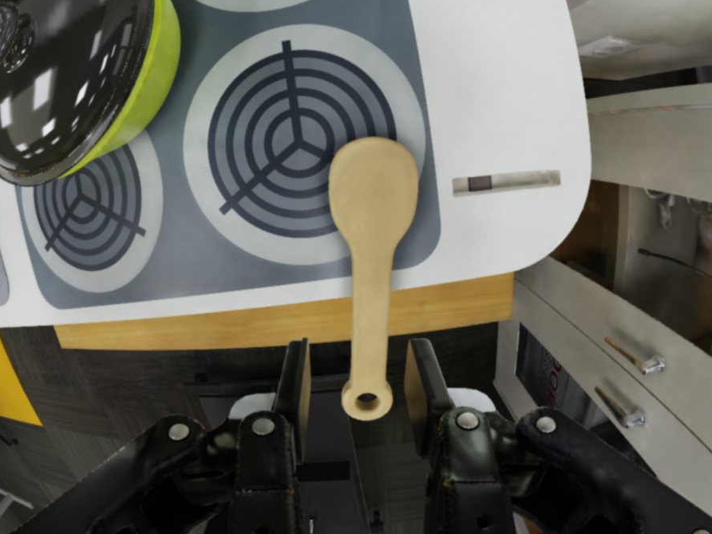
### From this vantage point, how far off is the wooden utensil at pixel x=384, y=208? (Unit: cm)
15.8 centimetres

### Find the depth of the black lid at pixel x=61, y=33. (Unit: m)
0.078 metres

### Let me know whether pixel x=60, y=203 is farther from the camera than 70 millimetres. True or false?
true

